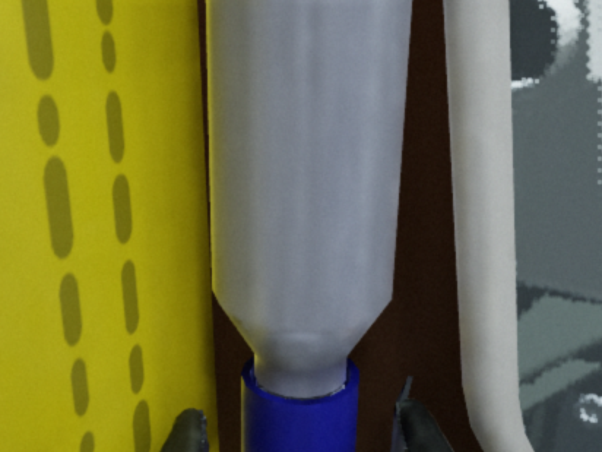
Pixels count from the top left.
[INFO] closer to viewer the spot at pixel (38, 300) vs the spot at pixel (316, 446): the spot at pixel (38, 300)
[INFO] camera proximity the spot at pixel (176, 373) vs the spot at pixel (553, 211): the spot at pixel (553, 211)
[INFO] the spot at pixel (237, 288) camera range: 8.6 centimeters
